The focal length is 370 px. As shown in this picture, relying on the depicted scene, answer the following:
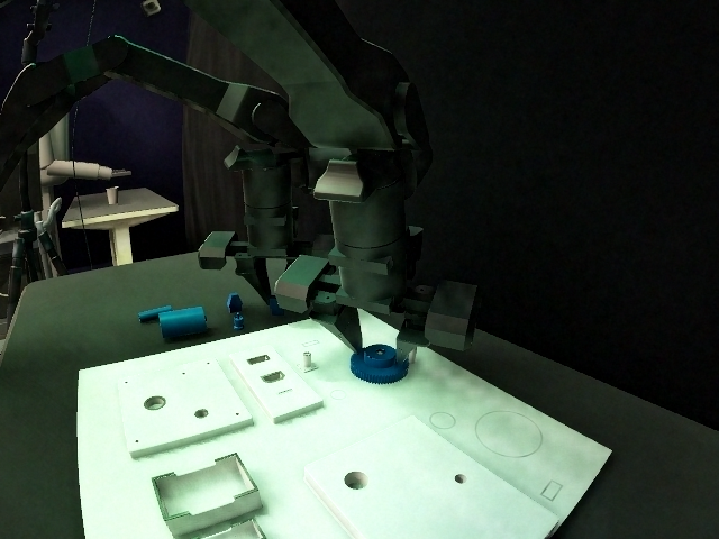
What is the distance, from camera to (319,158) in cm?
41.0

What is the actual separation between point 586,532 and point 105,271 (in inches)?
33.19

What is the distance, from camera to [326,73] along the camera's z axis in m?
0.16

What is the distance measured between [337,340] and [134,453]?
0.27m

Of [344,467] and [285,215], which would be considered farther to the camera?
[285,215]

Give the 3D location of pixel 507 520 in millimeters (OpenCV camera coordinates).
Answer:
(94, 160, 186)

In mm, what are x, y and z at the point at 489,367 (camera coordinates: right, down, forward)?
(150, 114, 401)

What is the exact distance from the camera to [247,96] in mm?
342

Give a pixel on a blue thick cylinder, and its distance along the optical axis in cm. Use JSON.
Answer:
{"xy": [171, 319], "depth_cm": 41.3}

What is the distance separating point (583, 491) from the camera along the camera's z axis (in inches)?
8.33

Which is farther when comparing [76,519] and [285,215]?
[285,215]

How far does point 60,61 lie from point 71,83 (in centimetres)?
2.8

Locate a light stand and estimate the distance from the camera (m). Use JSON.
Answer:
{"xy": [27, 221], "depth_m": 0.591}

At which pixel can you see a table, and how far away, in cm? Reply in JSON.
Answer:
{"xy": [101, 217], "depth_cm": 133.0}

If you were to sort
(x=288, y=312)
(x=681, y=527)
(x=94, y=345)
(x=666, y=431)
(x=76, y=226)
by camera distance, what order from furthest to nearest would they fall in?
(x=76, y=226) > (x=288, y=312) > (x=94, y=345) > (x=666, y=431) > (x=681, y=527)

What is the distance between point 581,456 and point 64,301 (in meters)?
0.74

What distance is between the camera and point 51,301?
1.574ft

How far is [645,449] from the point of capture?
0.25 m

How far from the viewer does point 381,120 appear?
19.7 cm

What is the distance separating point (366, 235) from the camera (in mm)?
262
